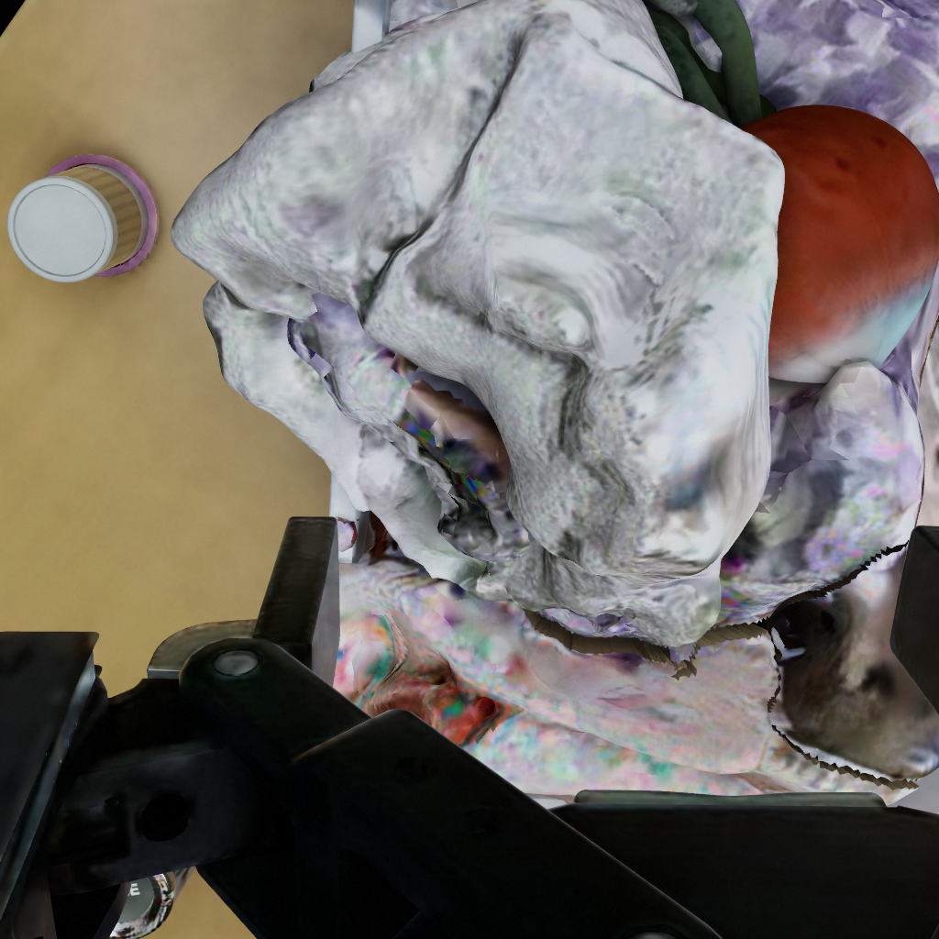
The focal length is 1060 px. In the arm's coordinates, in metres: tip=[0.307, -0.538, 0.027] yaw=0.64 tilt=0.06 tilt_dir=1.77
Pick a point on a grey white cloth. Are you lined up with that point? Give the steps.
Grey white cloth: pixel (495, 194)
Spot straight below the gripper: (545, 393)
Gap right in the picture ~ -0.012 m
Gap up in the picture ~ 0.045 m
Picture right, in the arm's axes = (cos(yaw), sin(yaw)) = (cos(0.64), sin(0.64)) = (0.802, 0.597)
Picture up, in the arm's axes = (-sin(yaw), cos(yaw)) = (-0.597, 0.802)
Move = gap right * picture right + gap up * picture up = -0.012 * (0.802, 0.597) + 0.045 * (-0.597, 0.802) = (-0.036, 0.029) m
New position = tip + move = (0.307, -0.538) + (-0.036, 0.029) = (0.271, -0.509) m
Length of the move = sqrt((-0.036)**2 + 0.029**2) = 0.046 m
Lined up (within 0.02 m)? 0.046 >= 0.02, so no
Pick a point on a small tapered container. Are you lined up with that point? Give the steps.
Small tapered container: pixel (86, 228)
Spot straight below the gripper: (545, 393)
Gap right in the picture ~ -0.157 m
Gap up in the picture ~ 0.016 m
Picture right, in the arm's axes = (cos(yaw), sin(yaw)) = (cos(0.64), sin(0.64)) = (0.802, 0.597)
Picture up, in the arm's axes = (-sin(yaw), cos(yaw)) = (-0.597, 0.802)
Move = gap right * picture right + gap up * picture up = -0.157 * (0.802, 0.597) + 0.016 * (-0.597, 0.802) = (-0.135, -0.081) m
New position = tip + move = (0.307, -0.538) + (-0.135, -0.081) = (0.172, -0.619) m
Length of the move = sqrt((-0.135)**2 + (-0.081)**2) = 0.157 m
Lined up (within 0.02 m)? 0.157 >= 0.02, so no
